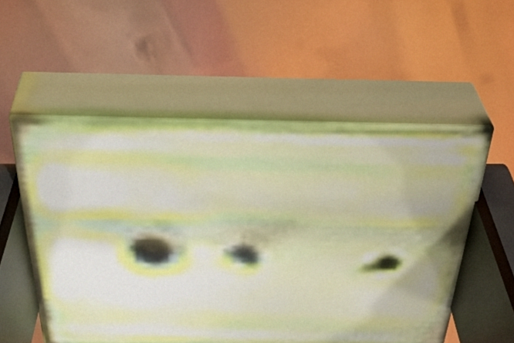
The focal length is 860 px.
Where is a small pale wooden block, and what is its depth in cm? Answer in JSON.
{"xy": [325, 253], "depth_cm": 12.6}
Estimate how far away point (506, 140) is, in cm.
21.2
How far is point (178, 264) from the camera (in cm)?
12.8
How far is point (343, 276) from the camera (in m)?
0.129
